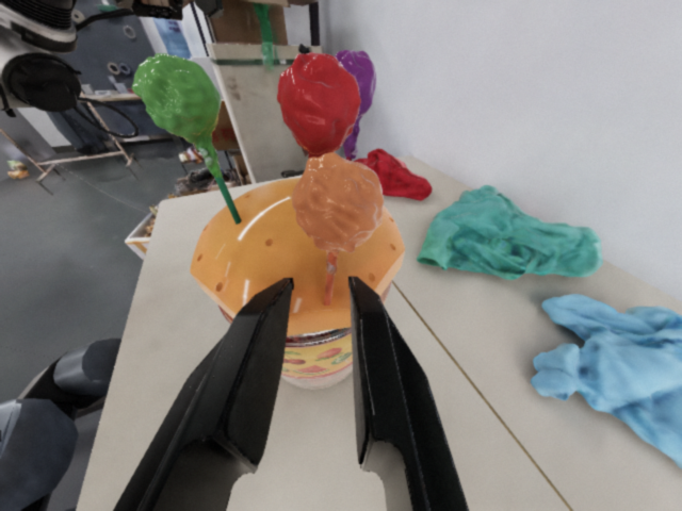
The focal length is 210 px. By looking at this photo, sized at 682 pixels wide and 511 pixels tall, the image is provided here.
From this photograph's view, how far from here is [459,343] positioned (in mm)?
293

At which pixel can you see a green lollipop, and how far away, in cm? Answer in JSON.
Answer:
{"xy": [166, 87], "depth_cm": 7.2}

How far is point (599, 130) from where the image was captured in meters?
0.375

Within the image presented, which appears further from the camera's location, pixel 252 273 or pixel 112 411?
pixel 112 411

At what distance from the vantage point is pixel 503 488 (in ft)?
0.647

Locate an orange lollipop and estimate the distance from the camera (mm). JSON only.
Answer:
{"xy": [322, 199], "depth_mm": 51}

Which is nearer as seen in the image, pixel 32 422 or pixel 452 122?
pixel 32 422

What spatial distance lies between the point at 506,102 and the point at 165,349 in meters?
0.823

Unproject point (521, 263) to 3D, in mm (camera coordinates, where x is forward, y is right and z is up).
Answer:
(329, 290, -13)

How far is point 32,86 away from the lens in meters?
0.221

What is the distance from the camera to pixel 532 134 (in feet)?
1.507

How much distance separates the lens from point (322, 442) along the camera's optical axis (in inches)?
8.55

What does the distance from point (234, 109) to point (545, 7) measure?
3.074 feet

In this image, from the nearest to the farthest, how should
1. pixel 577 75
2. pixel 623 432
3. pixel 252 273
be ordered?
pixel 252 273, pixel 623 432, pixel 577 75

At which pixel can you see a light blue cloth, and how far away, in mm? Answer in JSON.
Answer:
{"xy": [635, 364], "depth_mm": 224}

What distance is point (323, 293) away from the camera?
0.351 ft

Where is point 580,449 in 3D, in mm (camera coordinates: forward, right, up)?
(217, 253, -206)

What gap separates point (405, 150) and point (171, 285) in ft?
2.815

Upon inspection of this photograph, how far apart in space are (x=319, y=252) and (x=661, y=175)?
589mm

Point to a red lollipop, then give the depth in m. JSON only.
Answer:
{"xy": [319, 85], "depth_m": 0.061}

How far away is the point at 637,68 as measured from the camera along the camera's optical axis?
32.4 centimetres

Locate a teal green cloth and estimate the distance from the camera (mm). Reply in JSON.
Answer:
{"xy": [477, 217], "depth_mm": 381}
